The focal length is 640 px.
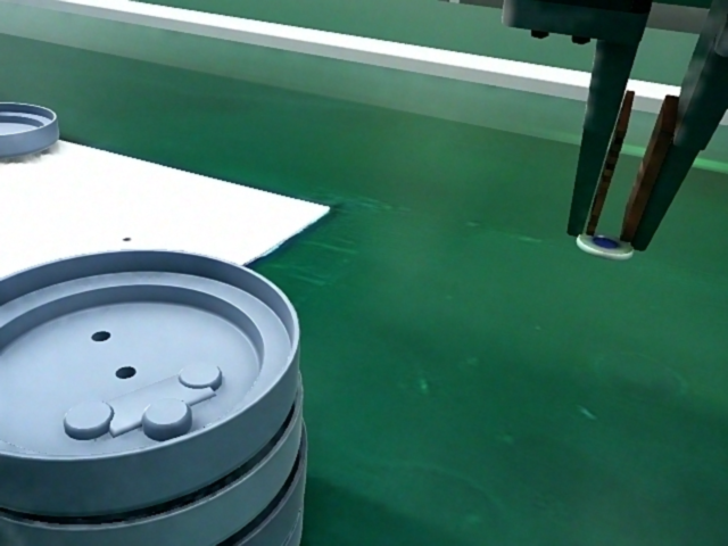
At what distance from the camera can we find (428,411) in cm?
18.3

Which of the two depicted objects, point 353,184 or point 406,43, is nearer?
point 353,184

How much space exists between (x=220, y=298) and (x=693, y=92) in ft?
0.351

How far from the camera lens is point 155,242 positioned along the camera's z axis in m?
0.258

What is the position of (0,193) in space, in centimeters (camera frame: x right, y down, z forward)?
(-16.3, -3.6, 28.8)

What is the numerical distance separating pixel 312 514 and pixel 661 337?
0.480ft

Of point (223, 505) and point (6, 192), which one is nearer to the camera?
point (223, 505)

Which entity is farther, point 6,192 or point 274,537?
point 6,192

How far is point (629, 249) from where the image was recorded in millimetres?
169

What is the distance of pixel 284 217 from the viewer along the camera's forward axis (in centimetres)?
29.0

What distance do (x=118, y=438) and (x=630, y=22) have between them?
0.116 metres

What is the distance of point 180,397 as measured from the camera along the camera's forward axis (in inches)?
4.41

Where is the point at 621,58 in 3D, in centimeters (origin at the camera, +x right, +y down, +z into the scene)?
(5.2, -4.4, 13.0)

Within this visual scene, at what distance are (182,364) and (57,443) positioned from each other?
27 millimetres

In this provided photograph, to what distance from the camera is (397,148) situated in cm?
39.8

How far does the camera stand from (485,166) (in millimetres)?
381

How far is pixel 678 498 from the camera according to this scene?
16.1 cm
